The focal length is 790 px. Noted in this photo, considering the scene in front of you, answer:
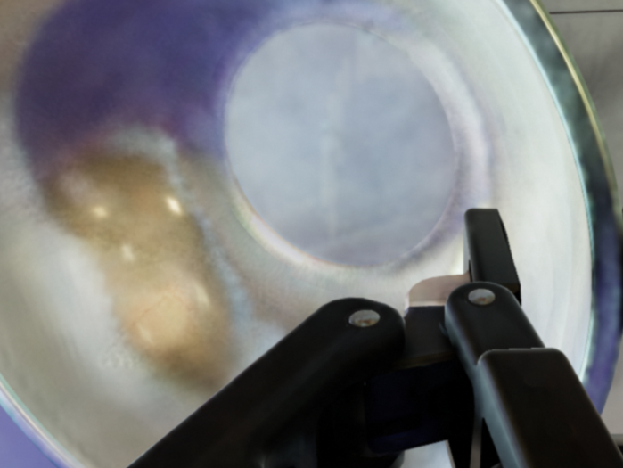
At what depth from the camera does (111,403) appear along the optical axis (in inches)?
10.15

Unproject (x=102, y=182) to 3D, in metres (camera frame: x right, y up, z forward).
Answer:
(-0.068, 0.017, 0.268)

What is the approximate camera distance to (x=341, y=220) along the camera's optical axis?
259 millimetres

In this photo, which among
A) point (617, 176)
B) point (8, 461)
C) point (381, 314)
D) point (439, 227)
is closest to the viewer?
point (381, 314)

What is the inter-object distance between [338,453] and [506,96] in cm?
11.5

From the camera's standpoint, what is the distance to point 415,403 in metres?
0.119

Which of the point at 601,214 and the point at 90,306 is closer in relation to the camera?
the point at 601,214

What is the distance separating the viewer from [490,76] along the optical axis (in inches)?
8.13

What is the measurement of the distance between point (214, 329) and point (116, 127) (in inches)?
2.91

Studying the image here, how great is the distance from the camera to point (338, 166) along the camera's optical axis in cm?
25.2

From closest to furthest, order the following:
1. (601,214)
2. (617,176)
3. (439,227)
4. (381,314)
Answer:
(381,314) → (601,214) → (617,176) → (439,227)

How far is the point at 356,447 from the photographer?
4.80 inches

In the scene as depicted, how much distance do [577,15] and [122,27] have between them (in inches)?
5.33

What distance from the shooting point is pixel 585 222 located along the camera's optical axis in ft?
0.560

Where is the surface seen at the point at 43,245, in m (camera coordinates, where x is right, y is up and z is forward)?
(-0.083, -0.003, 0.261)

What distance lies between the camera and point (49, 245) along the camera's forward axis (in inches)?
10.33

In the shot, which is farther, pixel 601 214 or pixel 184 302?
pixel 184 302

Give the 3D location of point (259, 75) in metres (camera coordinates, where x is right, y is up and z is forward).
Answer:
(-0.016, 0.051, 0.252)

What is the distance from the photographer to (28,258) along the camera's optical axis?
25.8 cm

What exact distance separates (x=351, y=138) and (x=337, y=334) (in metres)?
0.138

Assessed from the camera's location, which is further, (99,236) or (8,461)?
(8,461)

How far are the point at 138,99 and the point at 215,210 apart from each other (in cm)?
4.5

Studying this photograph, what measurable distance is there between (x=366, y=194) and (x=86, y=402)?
0.347 ft
